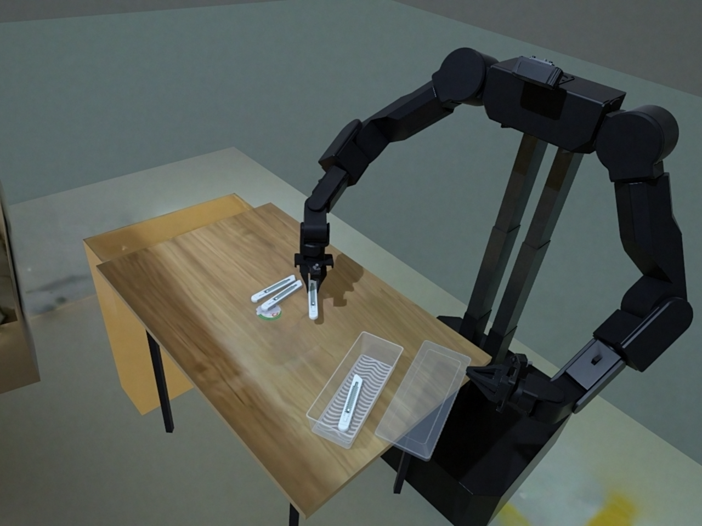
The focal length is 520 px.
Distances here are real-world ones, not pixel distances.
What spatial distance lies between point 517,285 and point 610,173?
0.496 meters

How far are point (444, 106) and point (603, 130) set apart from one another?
14.81 inches

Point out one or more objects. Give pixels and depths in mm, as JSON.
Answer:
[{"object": "white utility knife", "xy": [344, 427], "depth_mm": 1100}, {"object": "clear plastic case", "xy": [384, 354], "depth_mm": 1267}, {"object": "clear plastic lid", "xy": [431, 393], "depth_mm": 1083}, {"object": "wavy ribbed tray", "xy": [362, 393], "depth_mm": 1188}]

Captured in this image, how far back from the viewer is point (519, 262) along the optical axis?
1.431 metres

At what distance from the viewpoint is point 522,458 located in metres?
1.650

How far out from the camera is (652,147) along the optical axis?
96.5cm

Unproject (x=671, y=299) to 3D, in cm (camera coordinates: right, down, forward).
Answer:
(64.5, 7.4, 105.3)

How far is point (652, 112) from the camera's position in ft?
3.223

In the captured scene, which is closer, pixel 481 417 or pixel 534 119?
pixel 534 119

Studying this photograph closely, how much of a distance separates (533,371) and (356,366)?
0.981 meters

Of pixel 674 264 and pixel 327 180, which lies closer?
pixel 674 264

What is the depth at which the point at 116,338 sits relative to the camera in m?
1.751

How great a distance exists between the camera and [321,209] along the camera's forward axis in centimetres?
133.2

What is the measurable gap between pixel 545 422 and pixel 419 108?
77.7 cm

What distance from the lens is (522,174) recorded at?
132.6 cm

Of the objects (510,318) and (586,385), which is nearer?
(586,385)

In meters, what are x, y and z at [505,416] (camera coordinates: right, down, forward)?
(0.524, 0.522, 1.772)

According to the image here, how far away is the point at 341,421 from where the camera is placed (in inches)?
43.74
